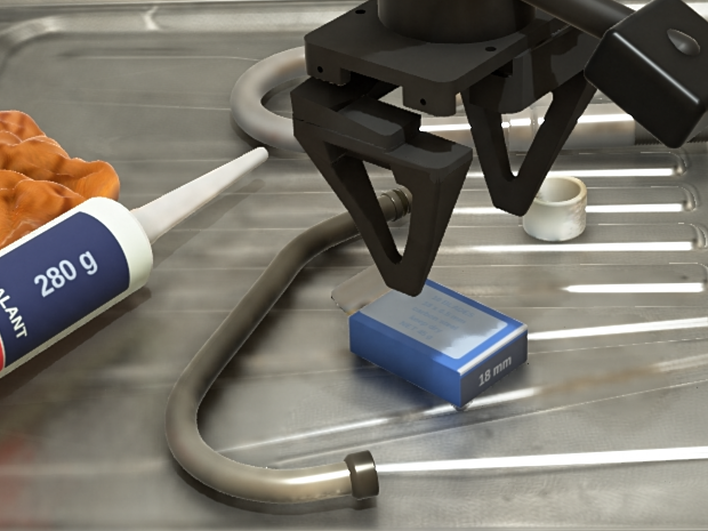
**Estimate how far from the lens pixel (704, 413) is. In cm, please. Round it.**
67 centimeters

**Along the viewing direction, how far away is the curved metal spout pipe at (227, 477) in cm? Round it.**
63 centimeters

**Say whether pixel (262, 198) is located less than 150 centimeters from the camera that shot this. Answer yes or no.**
yes

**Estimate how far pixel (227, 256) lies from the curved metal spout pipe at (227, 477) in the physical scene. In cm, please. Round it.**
18 centimeters

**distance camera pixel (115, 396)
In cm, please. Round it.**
70 centimeters

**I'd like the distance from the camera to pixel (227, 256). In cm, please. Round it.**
79 centimeters

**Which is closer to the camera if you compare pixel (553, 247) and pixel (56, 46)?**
pixel (553, 247)

